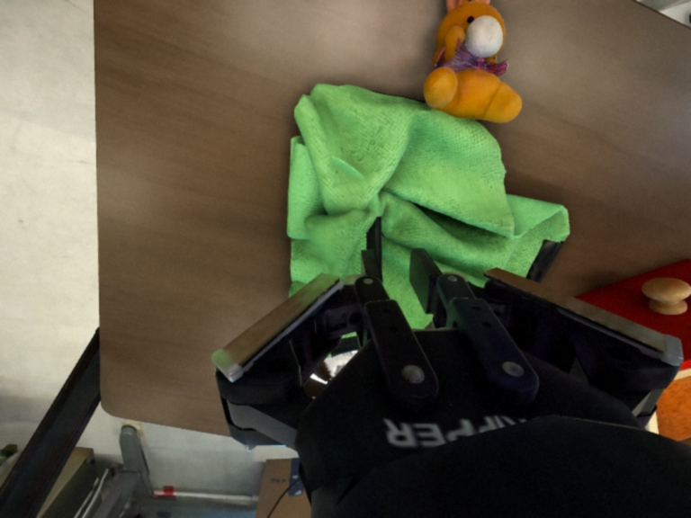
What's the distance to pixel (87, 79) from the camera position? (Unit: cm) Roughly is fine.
77 centimetres
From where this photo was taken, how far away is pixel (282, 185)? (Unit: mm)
209 millimetres
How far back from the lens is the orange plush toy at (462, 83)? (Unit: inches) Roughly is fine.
6 inches
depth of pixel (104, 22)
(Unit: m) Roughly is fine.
0.17 metres
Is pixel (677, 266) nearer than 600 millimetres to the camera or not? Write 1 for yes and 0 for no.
1
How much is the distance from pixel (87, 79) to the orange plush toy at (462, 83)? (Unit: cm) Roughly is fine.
104 centimetres
